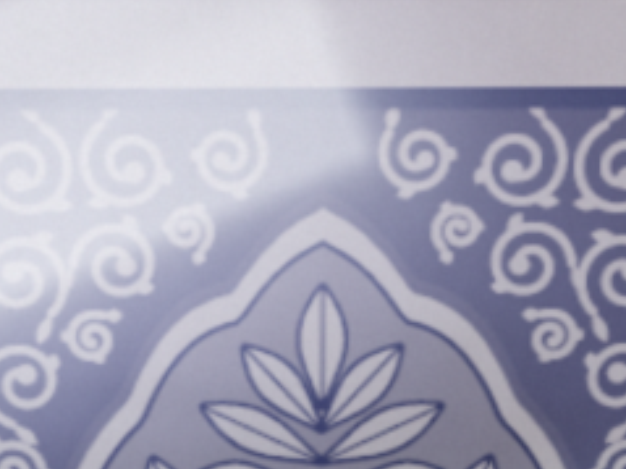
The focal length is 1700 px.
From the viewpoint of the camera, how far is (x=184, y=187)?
4.08 inches

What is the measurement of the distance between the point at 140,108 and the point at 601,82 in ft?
0.09

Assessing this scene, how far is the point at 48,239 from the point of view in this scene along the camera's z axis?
0.10 m

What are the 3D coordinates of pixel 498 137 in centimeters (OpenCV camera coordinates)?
(1.1, -0.6, 10.4)

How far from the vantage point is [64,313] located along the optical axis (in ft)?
0.34

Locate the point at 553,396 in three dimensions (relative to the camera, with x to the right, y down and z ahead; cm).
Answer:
(1.5, 1.0, 10.7)

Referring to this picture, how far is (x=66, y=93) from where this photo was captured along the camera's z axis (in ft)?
0.34

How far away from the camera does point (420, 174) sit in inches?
4.09

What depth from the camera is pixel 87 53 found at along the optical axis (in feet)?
0.34

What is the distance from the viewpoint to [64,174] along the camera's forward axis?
0.10 metres

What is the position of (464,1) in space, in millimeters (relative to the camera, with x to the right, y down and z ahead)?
(9, -14, 102)

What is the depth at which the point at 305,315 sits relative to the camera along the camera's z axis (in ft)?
0.34

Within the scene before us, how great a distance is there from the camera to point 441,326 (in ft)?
0.35
